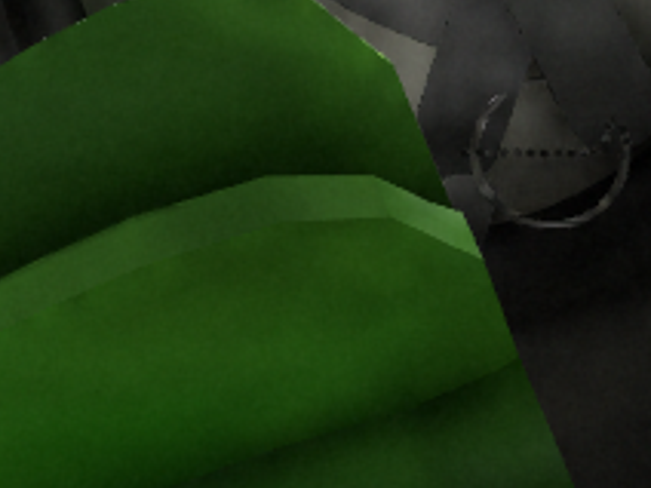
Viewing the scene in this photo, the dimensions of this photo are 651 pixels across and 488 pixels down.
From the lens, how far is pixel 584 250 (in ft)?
0.965

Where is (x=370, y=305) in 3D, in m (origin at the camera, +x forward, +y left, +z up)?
(0.058, -0.002, -0.002)

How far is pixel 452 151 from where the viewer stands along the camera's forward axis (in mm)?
289

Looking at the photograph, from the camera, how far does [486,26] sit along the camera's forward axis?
0.282 metres

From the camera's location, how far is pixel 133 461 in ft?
0.208

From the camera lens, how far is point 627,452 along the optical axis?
0.223m

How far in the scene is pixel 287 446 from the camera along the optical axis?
0.066 meters

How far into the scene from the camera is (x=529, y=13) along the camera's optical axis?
0.916 feet

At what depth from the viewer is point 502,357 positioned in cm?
6.5

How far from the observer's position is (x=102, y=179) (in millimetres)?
71

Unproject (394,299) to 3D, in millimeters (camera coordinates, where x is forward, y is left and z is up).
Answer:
(58, -3, -2)

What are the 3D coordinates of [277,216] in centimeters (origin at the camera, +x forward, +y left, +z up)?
(5.3, 0.2, 0.1)
